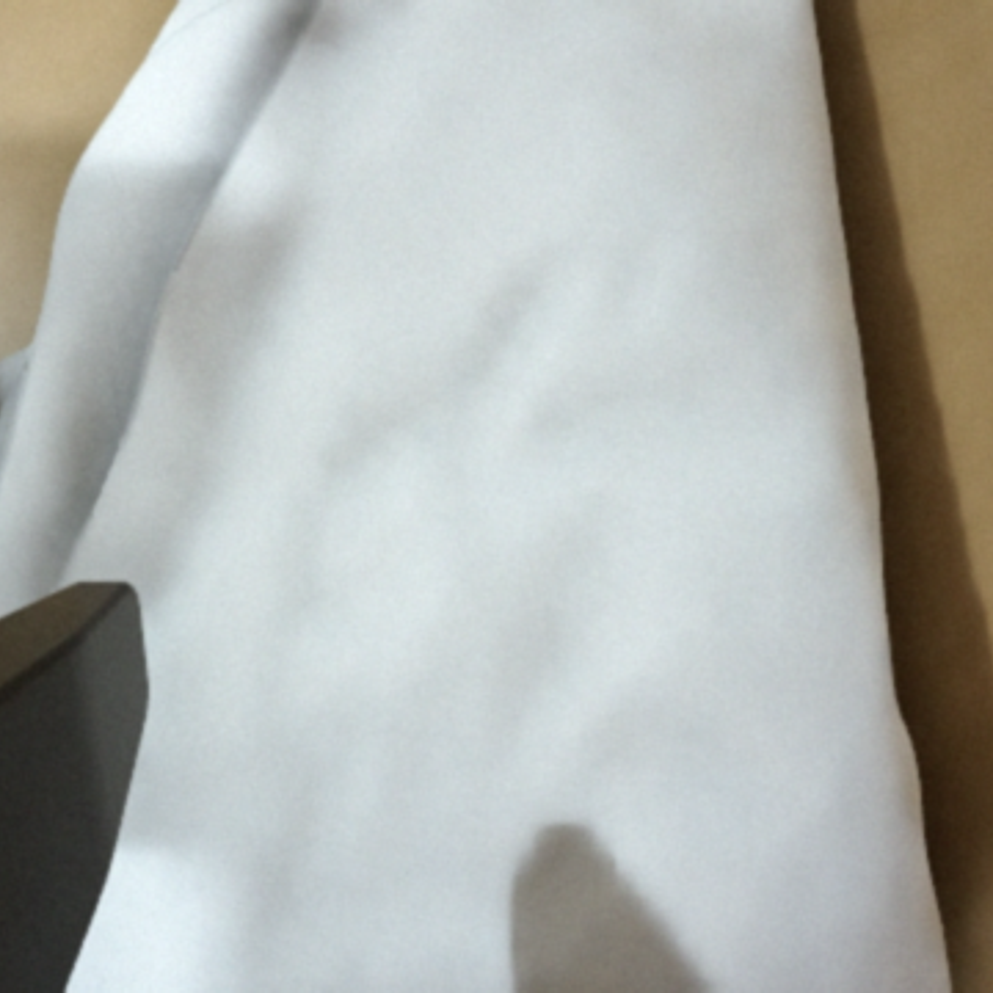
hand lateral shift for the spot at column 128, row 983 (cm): 5 left
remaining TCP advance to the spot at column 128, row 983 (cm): 2
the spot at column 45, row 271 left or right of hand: left
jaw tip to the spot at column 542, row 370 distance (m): 0.05
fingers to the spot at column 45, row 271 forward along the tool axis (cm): 8
